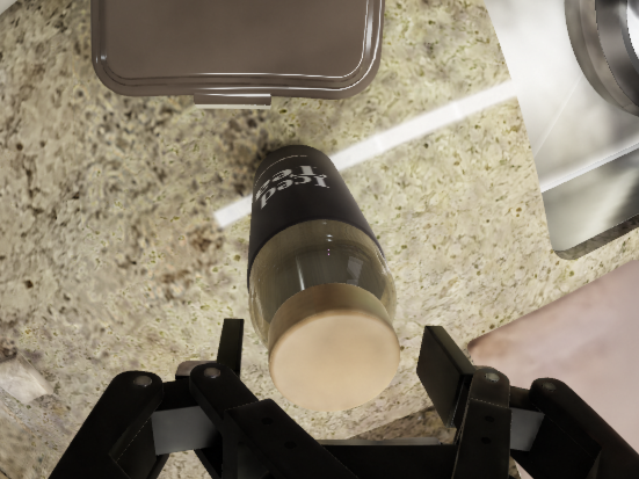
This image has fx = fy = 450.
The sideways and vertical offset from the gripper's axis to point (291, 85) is 0.8 cm left and 10.5 cm up.
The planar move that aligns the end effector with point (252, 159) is 3.5 cm left and 5.2 cm up.
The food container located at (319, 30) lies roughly 18.2 cm from the fingertips.
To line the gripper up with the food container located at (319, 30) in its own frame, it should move 0.7 cm right and 13.8 cm up.
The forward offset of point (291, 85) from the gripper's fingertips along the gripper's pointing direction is 13.0 cm.
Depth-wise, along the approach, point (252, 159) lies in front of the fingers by 20.9 cm.
